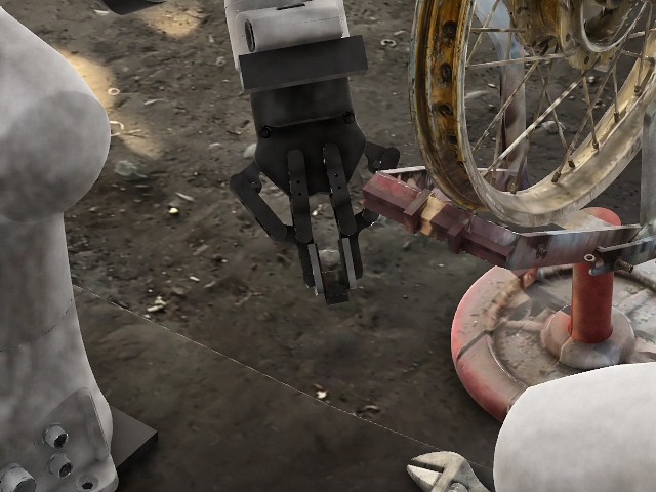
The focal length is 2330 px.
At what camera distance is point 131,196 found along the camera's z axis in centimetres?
203.8

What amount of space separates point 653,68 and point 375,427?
34.1cm

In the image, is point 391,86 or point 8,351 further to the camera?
point 391,86

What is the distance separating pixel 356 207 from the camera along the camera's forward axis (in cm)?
201.6

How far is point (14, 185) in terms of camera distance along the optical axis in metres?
1.427

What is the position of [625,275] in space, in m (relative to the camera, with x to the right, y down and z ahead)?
(0.245, 0.024, 1.916)

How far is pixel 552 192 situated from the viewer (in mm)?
1679

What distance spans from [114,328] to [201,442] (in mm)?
146

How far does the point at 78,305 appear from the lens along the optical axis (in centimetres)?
185.0

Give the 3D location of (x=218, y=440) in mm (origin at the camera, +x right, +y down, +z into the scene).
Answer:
(-81, 144, 1734)

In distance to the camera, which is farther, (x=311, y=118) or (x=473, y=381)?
(x=473, y=381)

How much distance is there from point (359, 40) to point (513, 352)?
0.323 metres

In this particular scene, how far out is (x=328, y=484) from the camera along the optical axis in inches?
66.79

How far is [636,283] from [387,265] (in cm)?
20.8

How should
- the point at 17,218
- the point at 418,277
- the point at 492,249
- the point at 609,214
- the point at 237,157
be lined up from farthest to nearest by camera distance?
the point at 237,157 > the point at 418,277 > the point at 609,214 > the point at 492,249 > the point at 17,218

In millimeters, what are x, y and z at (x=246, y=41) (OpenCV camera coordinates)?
(-59, -149, 1700)

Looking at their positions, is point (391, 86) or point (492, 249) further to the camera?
point (391, 86)

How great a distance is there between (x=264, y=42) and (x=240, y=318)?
33.2 centimetres

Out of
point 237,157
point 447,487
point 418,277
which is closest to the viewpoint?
point 447,487

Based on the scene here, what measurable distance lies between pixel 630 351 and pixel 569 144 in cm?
28.3

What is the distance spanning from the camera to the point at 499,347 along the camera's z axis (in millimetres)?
1859

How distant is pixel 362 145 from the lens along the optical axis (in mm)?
1731

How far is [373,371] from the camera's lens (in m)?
1.864
